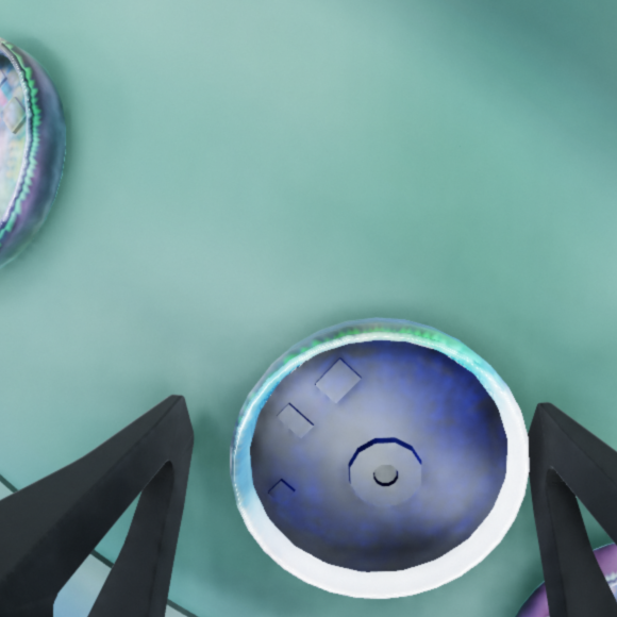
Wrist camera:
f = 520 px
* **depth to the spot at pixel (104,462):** 7.9 centimeters
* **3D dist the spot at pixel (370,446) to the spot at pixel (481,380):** 2.7 centimeters
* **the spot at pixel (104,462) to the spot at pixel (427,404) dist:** 6.4 centimeters
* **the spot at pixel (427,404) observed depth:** 10.5 centimeters
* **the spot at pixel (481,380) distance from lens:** 10.1 centimeters
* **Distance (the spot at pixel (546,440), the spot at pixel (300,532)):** 5.8 centimeters
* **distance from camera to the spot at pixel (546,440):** 9.7 centimeters
